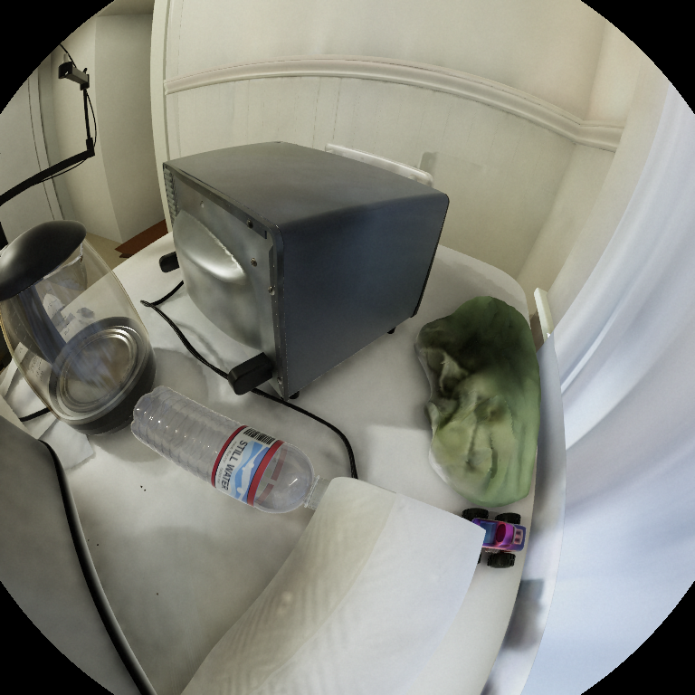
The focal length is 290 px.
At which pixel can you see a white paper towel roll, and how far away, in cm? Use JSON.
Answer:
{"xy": [374, 640], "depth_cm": 8.1}

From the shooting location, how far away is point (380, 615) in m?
0.090

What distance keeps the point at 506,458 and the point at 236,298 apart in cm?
31.0

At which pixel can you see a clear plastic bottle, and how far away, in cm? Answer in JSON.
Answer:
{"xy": [257, 458], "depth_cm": 20.5}

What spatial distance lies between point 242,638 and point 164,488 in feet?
0.603

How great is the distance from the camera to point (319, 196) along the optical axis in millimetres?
199

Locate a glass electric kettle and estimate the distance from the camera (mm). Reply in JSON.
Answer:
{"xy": [90, 384], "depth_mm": 182}

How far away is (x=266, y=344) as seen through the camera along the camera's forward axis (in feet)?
0.825

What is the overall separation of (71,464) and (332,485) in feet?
1.009

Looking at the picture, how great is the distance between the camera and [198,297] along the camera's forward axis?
266 millimetres

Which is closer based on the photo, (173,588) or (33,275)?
(33,275)

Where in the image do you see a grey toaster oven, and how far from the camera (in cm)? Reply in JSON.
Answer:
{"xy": [317, 220], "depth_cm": 17.1}

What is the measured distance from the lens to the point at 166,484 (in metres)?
0.224

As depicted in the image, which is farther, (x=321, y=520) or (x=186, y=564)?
(x=186, y=564)

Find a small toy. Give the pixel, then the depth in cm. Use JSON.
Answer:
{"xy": [498, 533], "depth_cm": 19.0}

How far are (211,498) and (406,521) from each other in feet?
0.639

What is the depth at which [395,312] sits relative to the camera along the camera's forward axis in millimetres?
349

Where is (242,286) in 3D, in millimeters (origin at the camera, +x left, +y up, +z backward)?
(84, 49, -216)

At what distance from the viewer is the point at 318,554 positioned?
0.126 meters

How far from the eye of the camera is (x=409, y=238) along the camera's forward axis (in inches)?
10.15

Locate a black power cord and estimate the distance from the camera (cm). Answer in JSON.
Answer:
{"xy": [193, 349], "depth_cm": 30.1}

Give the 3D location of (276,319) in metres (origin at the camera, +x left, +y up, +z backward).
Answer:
(0.052, 0.020, -0.205)
